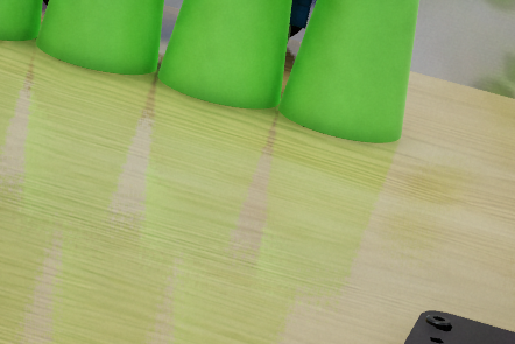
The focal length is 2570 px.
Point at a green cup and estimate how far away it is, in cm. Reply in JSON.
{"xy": [368, 99], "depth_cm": 121.8}
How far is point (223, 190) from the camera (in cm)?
109.8
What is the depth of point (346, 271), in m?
1.029
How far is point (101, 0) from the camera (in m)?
1.234
